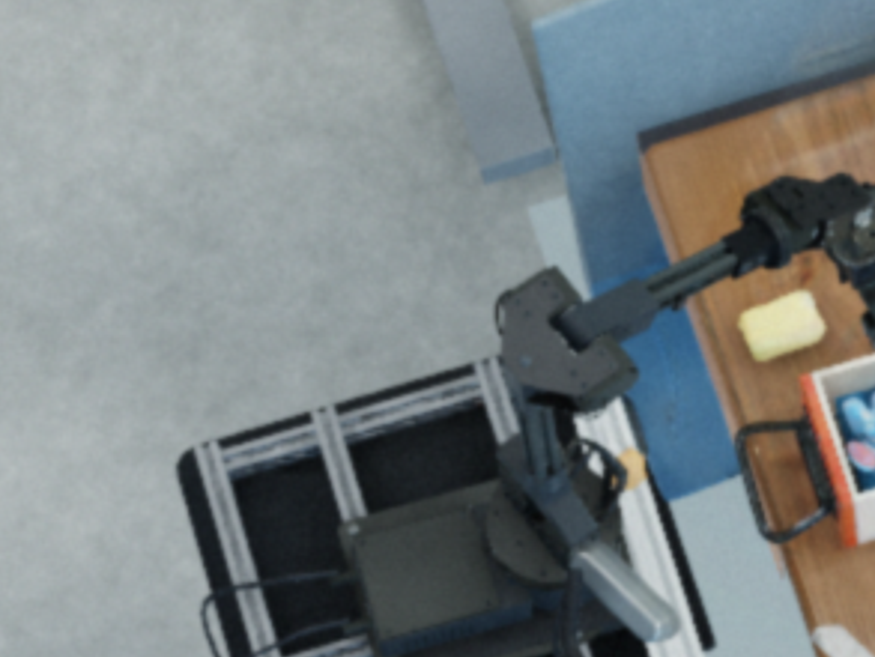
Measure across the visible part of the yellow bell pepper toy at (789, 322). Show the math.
Physical span ≈ 5.9 cm
Edges: (746, 339), (817, 312)
Apparent span = √((817 − 746)² + (339 − 312)²) = 76 px
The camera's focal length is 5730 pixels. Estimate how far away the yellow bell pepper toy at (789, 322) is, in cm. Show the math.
Distance from the camera = focal length × physical span / apparent span = 5730 × 5.9 / 76 = 444.8 cm
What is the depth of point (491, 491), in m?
4.374
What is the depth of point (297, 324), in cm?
519.3
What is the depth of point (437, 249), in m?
5.215
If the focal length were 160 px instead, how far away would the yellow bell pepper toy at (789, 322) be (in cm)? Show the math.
Distance from the camera = focal length × physical span / apparent span = 160 × 5.9 / 76 = 12.4 cm
